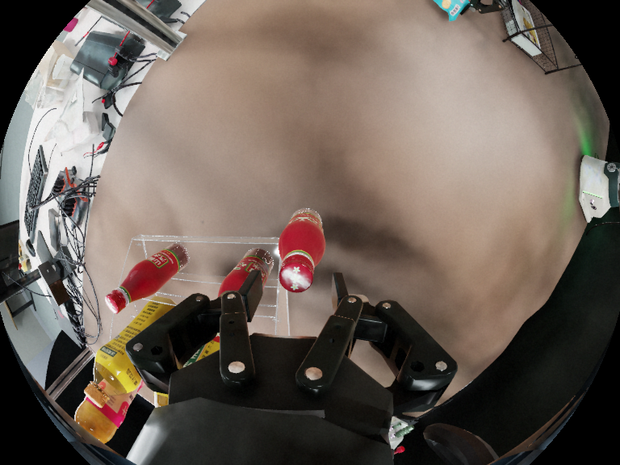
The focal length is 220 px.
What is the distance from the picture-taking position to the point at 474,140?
294mm

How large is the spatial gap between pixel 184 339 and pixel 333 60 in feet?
1.260

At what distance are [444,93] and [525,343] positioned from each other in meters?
0.713

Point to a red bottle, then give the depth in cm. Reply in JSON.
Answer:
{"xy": [147, 277], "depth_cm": 24.5}

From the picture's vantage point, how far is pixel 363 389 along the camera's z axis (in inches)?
2.39

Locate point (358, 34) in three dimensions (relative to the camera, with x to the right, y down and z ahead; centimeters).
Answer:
(8.1, -32.8, 25.4)

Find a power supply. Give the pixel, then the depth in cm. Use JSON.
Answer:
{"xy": [113, 81], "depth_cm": 25.1}

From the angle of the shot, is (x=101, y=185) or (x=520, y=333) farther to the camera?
(x=520, y=333)

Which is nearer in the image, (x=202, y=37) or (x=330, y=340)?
(x=330, y=340)

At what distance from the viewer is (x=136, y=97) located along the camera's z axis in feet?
0.922

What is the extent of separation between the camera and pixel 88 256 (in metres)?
0.383

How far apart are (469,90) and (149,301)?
0.664 metres

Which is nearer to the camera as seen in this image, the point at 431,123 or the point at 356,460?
the point at 356,460

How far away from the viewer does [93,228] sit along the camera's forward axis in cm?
36.0

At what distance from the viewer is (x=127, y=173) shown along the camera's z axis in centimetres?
32.5

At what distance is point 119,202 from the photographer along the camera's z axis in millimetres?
341

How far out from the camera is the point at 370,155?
313mm

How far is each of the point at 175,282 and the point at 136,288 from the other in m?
0.168

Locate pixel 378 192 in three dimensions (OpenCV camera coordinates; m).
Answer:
(0.106, -0.062, 0.328)
